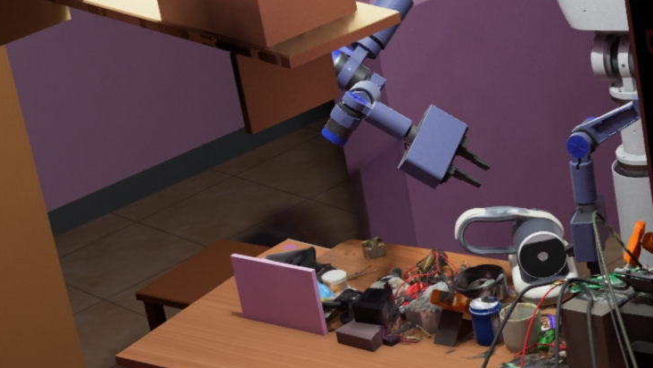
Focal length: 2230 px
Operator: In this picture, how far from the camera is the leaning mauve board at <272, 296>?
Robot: around 4.72 m
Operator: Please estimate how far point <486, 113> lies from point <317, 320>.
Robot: around 1.56 m
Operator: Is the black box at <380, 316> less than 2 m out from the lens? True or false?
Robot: false
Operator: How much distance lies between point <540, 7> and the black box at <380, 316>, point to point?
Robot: around 1.78 m
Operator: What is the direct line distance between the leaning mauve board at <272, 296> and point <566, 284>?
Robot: around 0.72 m
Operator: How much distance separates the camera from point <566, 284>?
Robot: around 4.29 m
